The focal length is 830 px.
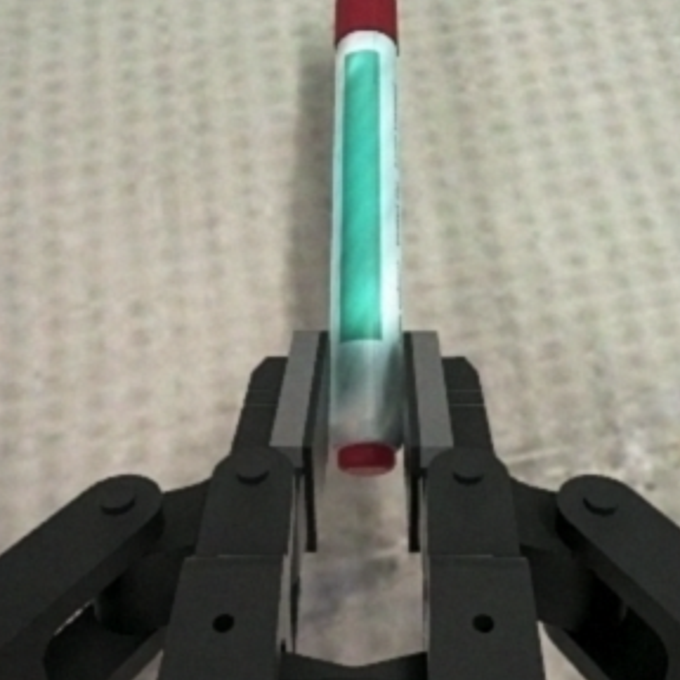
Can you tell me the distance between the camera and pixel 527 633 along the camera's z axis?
9.4 cm

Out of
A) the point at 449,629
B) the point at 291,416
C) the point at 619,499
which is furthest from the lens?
the point at 291,416

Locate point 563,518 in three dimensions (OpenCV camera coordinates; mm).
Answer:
(31, 24, 116)

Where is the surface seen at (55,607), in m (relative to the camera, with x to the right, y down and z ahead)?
(-0.034, 0.032, 0.107)

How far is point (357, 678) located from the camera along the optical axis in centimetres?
9.8

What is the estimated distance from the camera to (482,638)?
0.09 metres

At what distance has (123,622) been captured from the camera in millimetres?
125

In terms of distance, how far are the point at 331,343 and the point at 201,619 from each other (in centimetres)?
8.0

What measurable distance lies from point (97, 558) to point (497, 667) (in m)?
0.05

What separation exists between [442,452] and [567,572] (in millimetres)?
24

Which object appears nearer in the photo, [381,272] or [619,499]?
[619,499]

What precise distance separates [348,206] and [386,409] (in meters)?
0.05

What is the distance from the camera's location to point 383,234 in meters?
0.17

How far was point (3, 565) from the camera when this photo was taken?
112 mm

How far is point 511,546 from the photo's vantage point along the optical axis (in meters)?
0.11

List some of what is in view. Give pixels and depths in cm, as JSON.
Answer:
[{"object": "marker", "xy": [369, 355], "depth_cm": 16.4}]

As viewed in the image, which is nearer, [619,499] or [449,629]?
[449,629]

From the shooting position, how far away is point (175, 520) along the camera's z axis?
0.409 ft
